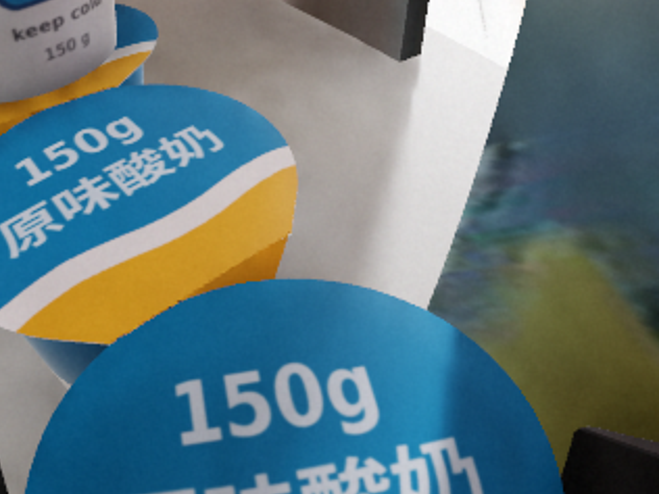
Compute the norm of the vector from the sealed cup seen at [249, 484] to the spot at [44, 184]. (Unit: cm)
About 7cm.

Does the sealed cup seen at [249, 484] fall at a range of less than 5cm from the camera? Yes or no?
no

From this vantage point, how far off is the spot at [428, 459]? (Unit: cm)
I'd say 7cm.

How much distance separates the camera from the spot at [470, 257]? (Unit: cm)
The spot at [470, 257] sits about 11cm away.

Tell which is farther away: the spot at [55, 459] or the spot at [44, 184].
The spot at [44, 184] is farther.

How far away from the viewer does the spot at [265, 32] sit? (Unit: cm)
Estimated at 35cm.

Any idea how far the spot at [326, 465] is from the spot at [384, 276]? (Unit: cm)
approx 15cm

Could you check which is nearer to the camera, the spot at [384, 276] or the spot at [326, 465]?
The spot at [326, 465] is the nearer one.

